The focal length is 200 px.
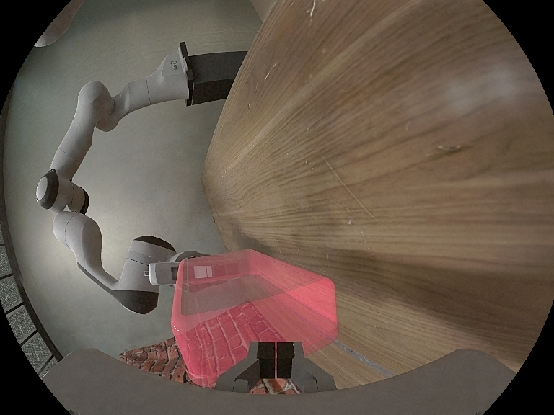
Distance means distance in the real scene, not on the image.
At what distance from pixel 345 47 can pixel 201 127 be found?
1160mm

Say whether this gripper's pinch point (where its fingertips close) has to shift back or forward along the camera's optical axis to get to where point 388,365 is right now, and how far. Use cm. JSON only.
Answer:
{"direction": "forward", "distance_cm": 7.1}

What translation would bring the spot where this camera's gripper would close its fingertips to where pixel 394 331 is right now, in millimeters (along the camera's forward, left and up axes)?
(53, -122, -42)

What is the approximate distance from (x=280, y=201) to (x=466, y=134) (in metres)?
0.237

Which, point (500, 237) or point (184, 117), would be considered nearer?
point (500, 237)

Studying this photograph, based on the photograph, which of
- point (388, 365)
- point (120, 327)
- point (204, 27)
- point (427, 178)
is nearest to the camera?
point (427, 178)

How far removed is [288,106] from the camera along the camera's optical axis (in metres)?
0.190

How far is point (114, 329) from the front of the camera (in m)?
0.780

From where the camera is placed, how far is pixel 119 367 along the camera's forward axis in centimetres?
4.7

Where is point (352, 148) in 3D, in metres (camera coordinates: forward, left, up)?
(0.143, -0.058, 0.046)

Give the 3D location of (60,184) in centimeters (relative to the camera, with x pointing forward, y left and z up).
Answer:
(32.7, 61.3, 6.6)

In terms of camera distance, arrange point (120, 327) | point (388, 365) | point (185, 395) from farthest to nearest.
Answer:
1. point (120, 327)
2. point (388, 365)
3. point (185, 395)

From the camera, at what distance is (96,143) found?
809mm

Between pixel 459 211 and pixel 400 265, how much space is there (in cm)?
6.9

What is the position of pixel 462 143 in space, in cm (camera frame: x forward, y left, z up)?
(7.0, -9.8, 3.4)

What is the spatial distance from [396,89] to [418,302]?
160 mm

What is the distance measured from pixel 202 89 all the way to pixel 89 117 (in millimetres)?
402

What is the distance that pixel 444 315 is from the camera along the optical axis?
0.101 m

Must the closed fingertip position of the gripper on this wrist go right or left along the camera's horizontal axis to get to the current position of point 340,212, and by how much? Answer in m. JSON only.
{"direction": "right", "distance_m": 0.060}

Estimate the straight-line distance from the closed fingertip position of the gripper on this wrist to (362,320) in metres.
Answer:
0.152

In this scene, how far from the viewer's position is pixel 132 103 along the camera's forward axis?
1.583 feet

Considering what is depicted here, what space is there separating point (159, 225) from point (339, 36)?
112.8cm

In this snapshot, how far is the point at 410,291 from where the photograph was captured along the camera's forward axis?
0.130 m

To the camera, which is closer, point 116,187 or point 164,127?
point 116,187

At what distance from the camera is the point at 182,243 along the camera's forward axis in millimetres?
1018

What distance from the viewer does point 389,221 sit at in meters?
0.134

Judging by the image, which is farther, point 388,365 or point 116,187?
point 116,187
